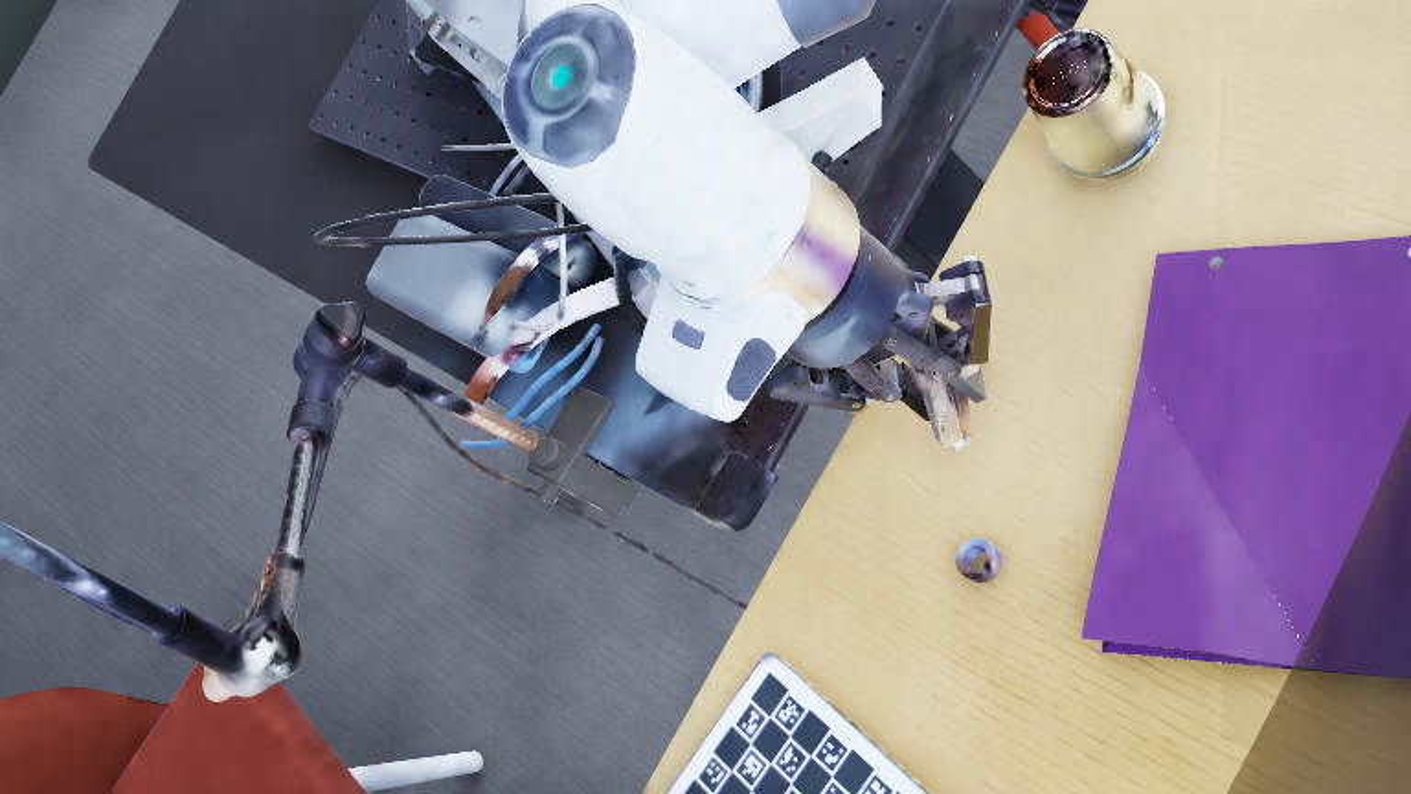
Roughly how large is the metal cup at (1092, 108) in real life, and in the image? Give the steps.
Real size ≈ 9.3 cm
Endpoints: (1036, 52), (1146, 162)
Size in pixels = √((1146 − 1036)² + (162 − 52)²) = 156 px
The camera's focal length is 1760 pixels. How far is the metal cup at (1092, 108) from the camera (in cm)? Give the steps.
Distance = focal length × real size ÷ size in pixels = 1760 × 9.3 ÷ 156 = 104.9 cm
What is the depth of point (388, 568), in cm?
241.7
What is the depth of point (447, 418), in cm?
246.2
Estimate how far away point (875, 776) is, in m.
0.98
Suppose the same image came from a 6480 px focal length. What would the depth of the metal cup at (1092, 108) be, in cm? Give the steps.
Distance = focal length × real size ÷ size in pixels = 6480 × 9.3 ÷ 156 = 386.3 cm
